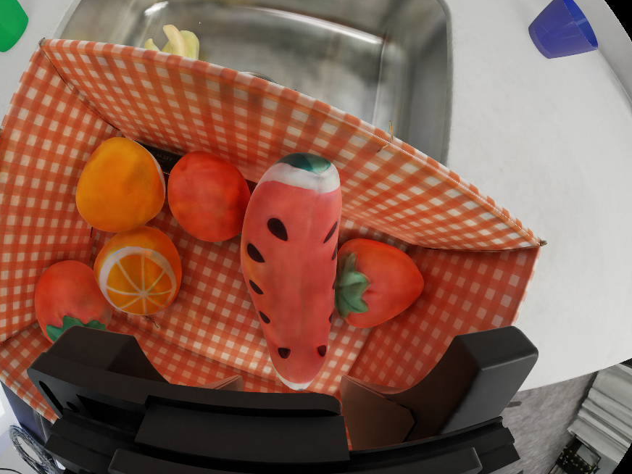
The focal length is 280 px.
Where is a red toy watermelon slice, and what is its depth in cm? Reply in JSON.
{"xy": [286, 262], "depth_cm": 12.0}
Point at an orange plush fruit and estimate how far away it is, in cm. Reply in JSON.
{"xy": [115, 171], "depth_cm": 11.8}
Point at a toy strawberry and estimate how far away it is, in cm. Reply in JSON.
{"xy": [372, 282], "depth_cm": 14.0}
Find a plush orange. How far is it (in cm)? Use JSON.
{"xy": [145, 267], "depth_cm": 13.0}
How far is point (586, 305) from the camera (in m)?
0.22
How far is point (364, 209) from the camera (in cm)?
14.4
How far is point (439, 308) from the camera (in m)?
0.14
